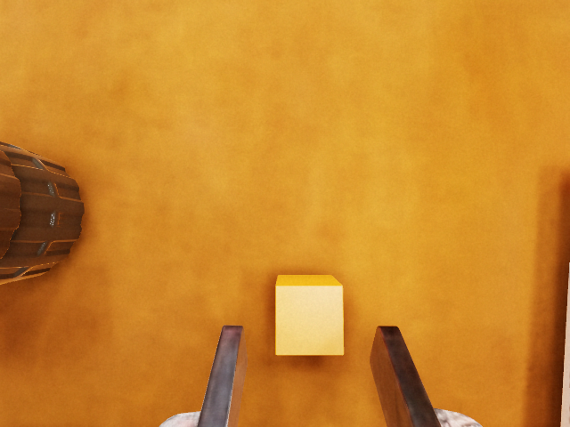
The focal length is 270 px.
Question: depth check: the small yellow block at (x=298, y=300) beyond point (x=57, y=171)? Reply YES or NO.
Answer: NO

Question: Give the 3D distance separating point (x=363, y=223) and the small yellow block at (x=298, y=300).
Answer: approx. 5.1 cm

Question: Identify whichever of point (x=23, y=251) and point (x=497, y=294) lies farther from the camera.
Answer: point (x=497, y=294)

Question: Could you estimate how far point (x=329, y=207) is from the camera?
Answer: approx. 12.8 cm

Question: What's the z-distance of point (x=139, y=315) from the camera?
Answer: approx. 12.5 cm

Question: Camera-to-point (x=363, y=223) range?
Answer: approx. 12.8 cm

